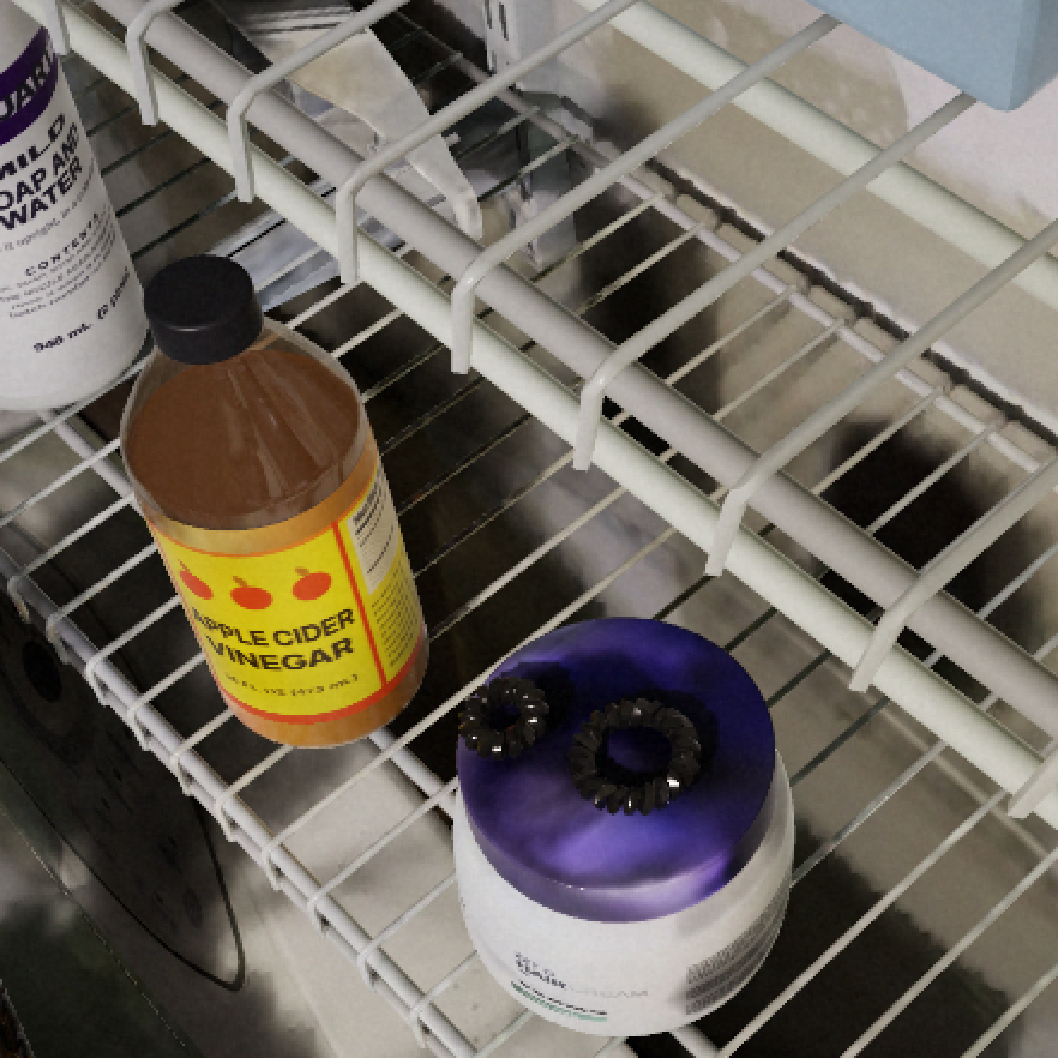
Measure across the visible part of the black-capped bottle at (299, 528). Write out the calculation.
Physical span ≈ 6.9 cm
Edges: (168, 572), (390, 498)
Span in pixels = sqrt((390 - 168)^2 + (572 - 498)^2) = 234 px
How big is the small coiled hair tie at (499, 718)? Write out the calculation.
Physical span ≈ 2.5 cm
Edges: (461, 718), (546, 718)
Span in pixels = 546 - 461 = 85 px
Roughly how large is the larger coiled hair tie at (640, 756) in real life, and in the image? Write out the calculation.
Physical span ≈ 3.6 cm
Edges: (568, 756), (700, 756)
Span in pixels = 700 - 568 = 132 px
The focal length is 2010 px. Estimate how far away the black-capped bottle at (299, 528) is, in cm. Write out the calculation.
Depth = focal length * physical span / span in pixels = 2010 * 6.9 / 234 = 59.3 cm
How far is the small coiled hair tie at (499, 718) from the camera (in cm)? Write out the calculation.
Depth = focal length * physical span / span in pixels = 2010 * 2.5 / 85 = 59.1 cm
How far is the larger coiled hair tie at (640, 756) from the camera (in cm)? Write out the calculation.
Depth = focal length * physical span / span in pixels = 2010 * 3.6 / 132 = 54.8 cm
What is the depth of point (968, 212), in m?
0.270
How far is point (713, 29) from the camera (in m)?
0.780
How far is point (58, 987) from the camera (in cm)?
95.5
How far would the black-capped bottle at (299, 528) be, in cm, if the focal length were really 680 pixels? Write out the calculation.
Depth = focal length * physical span / span in pixels = 680 * 6.9 / 234 = 20.1 cm
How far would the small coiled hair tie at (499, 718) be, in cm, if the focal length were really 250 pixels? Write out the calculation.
Depth = focal length * physical span / span in pixels = 250 * 2.5 / 85 = 7.4 cm
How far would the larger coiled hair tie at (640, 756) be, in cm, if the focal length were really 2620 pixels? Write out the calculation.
Depth = focal length * physical span / span in pixels = 2620 * 3.6 / 132 = 71.5 cm
